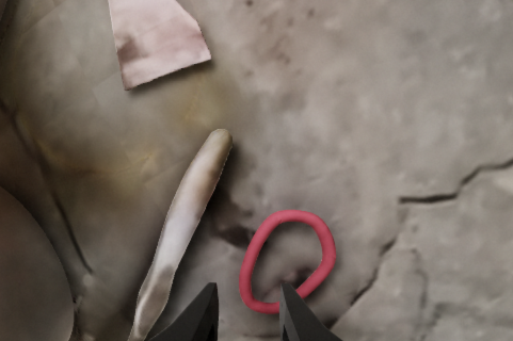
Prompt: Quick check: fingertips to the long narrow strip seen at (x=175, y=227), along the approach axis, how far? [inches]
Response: 0.6 inches

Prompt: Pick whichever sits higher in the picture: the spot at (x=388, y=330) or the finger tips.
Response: the finger tips

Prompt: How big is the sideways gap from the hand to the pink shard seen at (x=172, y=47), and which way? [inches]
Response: left by 1.1 inches

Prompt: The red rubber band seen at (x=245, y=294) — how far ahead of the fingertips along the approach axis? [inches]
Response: 0.6 inches

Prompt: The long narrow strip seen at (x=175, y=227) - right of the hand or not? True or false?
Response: false

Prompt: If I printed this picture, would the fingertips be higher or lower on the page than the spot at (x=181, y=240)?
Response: lower

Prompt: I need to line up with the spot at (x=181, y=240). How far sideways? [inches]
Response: left by 1.0 inches

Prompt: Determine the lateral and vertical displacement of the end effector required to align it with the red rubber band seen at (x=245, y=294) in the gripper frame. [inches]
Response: left by 0.1 inches / down by 0.6 inches

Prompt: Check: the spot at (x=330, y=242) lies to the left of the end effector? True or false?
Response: false

